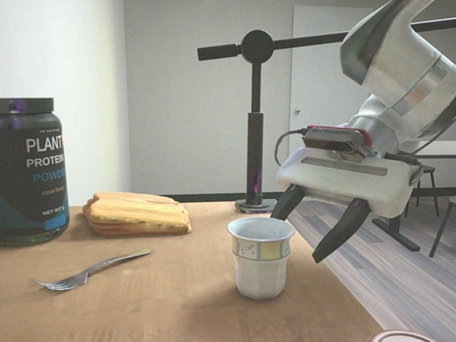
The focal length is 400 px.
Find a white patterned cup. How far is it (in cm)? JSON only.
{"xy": [257, 250], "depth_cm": 46.7}
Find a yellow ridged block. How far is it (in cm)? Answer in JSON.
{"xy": [133, 221], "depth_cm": 69.0}
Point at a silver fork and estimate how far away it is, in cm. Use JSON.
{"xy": [77, 282], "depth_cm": 52.2}
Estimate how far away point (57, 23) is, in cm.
161.2
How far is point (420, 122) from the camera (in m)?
0.549
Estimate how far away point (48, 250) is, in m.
0.629
